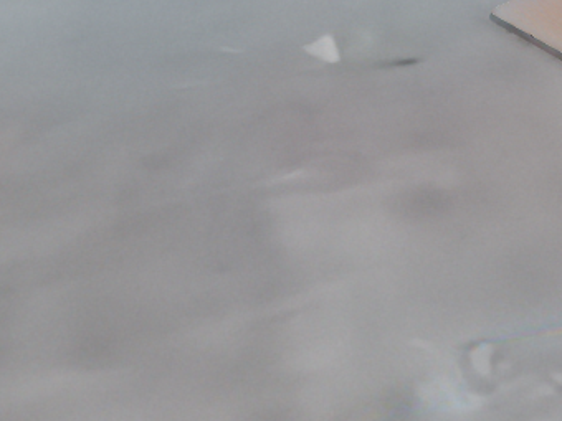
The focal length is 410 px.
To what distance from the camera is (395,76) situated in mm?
318

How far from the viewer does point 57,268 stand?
226 millimetres

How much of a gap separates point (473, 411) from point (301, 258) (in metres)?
0.110

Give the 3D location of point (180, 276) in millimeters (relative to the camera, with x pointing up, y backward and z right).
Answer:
(-37, -212, -47)

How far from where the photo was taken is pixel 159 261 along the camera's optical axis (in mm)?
221

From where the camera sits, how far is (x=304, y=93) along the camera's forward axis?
1.029 feet

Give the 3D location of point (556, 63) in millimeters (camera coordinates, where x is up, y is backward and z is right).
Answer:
(108, -310, 212)

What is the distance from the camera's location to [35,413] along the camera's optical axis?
17.2 cm

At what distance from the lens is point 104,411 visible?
167mm

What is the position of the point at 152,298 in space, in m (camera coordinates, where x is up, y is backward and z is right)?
(-0.046, -0.205, -0.058)

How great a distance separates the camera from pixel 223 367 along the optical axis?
0.173m

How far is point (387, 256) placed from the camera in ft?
0.666

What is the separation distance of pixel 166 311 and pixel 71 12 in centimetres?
32.7

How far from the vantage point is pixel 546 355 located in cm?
15.2
